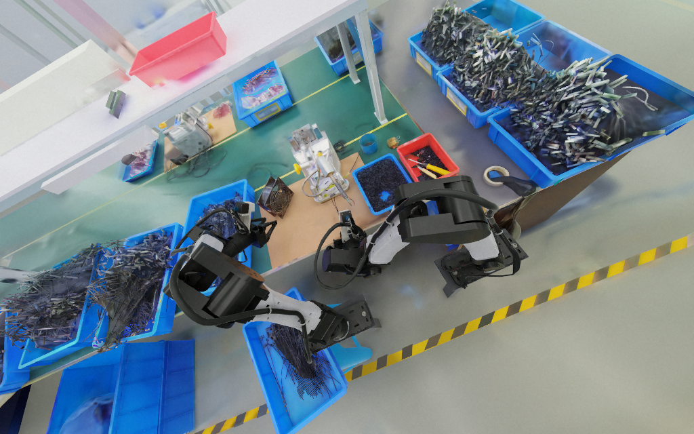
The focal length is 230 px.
Quick one: depth of the spot at (x=284, y=340)? Measure in centimetres. Use a full sentence. Seen from the camera, the spot at (x=284, y=340) lies at a depth of 92 cm.
What is the depth value of the spot at (x=173, y=426)? Measure in centimetres. Use a full sentence. The distance from the camera to the spot at (x=173, y=426) is 127 cm.
From the spot at (x=491, y=169), how far is the cables located at (x=133, y=285)? Measure in centimetres. Use a full sentence. The actual distance between the spot at (x=491, y=169) and the cables located at (x=133, y=285) is close to 131 cm.
What depth does the camera see the cables located at (x=133, y=285) at? Measure in centimetres. Use a full sentence. The depth at the cables located at (x=133, y=285) is 83 cm.
Compute the depth of the spot at (x=331, y=171) in camera coordinates. Measure in centimetres. Use a full sentence. The spot at (x=331, y=171) has a depth from the camera of 72 cm.
Would you say the spot at (x=491, y=169) lies more than 31 cm from where the camera is? yes
Work out how far the spot at (x=168, y=266) is from the camera's viewpoint. Measure in centimetres. Use a full sentence. Relative to the camera, the spot at (x=168, y=266) sits at a depth of 86 cm.
how far away is the spot at (x=145, y=158) from the camera in this shot
Measure in centimetres. Use a full sentence. The z-distance from the camera to the spot at (x=145, y=158) is 134 cm.
